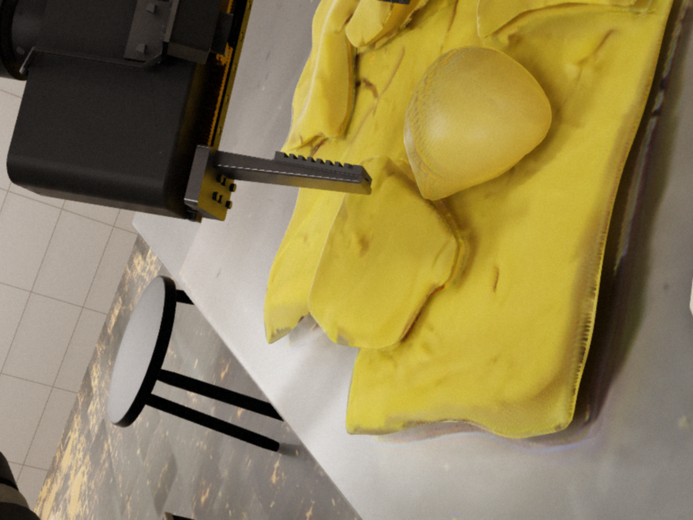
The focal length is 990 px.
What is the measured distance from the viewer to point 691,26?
0.391 metres

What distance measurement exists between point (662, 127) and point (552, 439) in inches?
5.14

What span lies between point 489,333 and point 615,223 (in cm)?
6.9

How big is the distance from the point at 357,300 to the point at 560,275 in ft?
0.493

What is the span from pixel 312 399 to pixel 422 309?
0.535ft

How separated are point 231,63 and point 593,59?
0.528 ft

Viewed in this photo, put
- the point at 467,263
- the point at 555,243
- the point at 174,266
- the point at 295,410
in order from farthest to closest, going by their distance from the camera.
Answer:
the point at 174,266, the point at 295,410, the point at 467,263, the point at 555,243

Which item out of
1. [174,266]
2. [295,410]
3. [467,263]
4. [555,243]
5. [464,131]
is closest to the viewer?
[555,243]

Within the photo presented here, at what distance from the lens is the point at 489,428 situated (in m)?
0.399

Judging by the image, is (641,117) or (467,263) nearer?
(641,117)

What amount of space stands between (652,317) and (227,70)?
8.29 inches

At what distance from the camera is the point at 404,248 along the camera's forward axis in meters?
0.489

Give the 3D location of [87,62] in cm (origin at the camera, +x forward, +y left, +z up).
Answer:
(42.9, 11.1, 8.5)

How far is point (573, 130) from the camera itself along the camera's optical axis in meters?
0.420

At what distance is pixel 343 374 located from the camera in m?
0.586

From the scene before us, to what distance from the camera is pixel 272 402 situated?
67.6cm

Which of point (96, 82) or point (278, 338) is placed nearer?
point (96, 82)

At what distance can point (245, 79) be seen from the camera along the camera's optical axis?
41.69 inches

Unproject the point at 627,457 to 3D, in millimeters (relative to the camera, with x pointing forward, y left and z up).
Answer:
(345, -99, -69)

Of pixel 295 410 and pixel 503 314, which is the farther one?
pixel 295 410

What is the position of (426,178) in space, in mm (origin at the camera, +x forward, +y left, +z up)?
(454, -37, 37)

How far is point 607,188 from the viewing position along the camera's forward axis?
38.3 cm

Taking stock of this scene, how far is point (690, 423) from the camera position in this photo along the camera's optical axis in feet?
1.061
